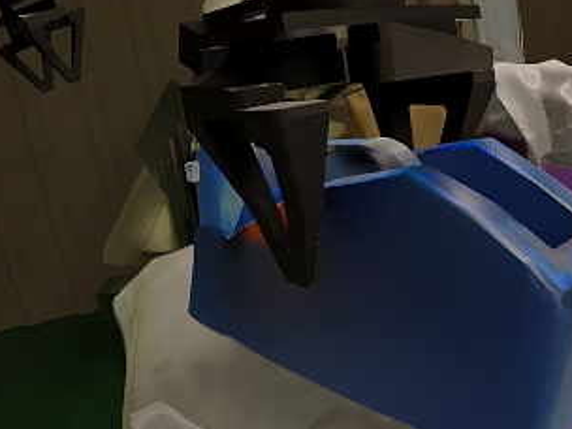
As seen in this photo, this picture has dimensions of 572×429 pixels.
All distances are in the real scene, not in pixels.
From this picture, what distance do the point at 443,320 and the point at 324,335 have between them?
0.208 feet

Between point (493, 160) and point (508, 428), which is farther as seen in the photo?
point (493, 160)

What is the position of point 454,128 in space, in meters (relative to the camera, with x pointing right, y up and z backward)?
(0.072, 0.038, -0.246)

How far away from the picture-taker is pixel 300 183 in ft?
0.640

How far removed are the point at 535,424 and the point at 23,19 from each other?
1.815 ft

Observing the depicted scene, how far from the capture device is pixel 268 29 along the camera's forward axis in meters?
0.183

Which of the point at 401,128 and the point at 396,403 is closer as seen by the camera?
the point at 396,403

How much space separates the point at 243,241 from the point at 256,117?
0.106 meters

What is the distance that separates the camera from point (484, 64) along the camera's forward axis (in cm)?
23.7

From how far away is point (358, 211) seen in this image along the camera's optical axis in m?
0.204

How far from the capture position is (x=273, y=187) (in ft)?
1.037

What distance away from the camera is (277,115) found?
7.02 inches

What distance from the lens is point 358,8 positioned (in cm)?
19.2

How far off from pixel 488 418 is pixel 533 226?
73 millimetres

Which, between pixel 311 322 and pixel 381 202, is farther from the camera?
pixel 311 322

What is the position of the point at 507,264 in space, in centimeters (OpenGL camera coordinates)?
(6.5, -1.3, -16.4)

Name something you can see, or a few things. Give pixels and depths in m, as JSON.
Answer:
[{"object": "blue tape dispenser", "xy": [422, 313], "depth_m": 0.190}]

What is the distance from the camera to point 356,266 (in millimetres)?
211
